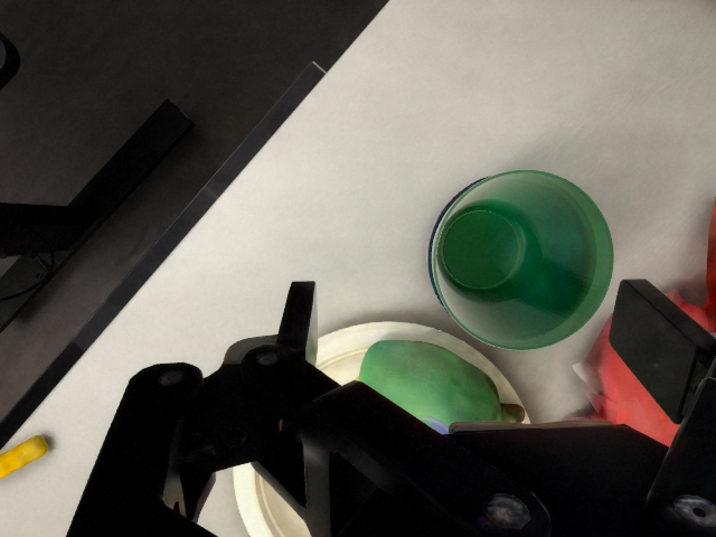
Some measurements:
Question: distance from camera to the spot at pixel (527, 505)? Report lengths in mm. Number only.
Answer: 73

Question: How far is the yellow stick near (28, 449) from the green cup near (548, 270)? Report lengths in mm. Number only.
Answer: 322

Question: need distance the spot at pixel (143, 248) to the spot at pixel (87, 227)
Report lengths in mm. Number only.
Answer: 137

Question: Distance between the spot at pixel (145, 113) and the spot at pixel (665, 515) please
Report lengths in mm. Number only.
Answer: 1268

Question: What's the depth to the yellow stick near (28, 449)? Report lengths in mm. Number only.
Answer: 333

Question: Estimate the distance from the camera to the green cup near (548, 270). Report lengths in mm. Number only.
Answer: 289

